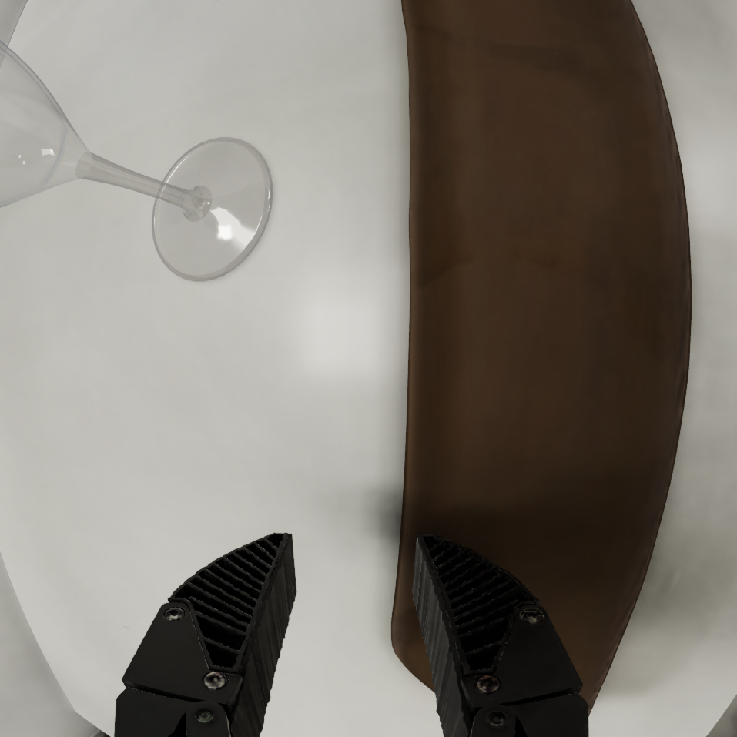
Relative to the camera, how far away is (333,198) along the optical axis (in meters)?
0.162

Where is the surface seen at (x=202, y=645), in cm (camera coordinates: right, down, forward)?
(-3.6, 6.1, 7.1)

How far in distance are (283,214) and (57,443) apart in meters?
0.229

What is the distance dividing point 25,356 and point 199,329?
18.2 cm

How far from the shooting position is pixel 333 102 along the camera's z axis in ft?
0.516

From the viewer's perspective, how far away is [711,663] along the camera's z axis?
13.4cm

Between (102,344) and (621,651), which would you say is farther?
(102,344)

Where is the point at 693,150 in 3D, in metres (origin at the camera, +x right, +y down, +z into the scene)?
(0.140, -0.093, 0.120)

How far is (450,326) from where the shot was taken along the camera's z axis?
14.2cm

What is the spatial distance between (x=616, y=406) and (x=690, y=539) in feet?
0.273

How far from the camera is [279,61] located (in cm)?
16.1

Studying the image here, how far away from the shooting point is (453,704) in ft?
0.215

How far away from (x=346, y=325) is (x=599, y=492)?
125 mm

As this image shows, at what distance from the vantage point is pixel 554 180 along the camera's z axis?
5.09 inches

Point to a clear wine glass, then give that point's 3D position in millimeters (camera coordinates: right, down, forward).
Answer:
[21,139], at (-86, -57, 64)

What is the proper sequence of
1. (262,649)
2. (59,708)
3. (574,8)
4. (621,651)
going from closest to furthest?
(262,649)
(574,8)
(621,651)
(59,708)

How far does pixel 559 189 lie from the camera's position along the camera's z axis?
130 millimetres

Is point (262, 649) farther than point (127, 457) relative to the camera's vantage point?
No
